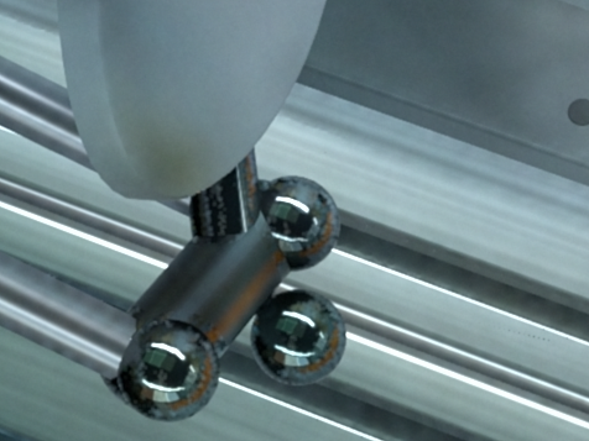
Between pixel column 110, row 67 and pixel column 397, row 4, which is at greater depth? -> Pixel column 397, row 4.
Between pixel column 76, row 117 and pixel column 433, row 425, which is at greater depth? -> Pixel column 433, row 425.
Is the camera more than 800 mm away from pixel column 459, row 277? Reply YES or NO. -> NO.
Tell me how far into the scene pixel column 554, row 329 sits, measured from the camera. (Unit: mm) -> 507 mm.
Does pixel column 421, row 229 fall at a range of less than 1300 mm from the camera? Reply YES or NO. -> YES.
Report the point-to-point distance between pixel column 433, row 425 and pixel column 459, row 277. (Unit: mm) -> 38 mm.
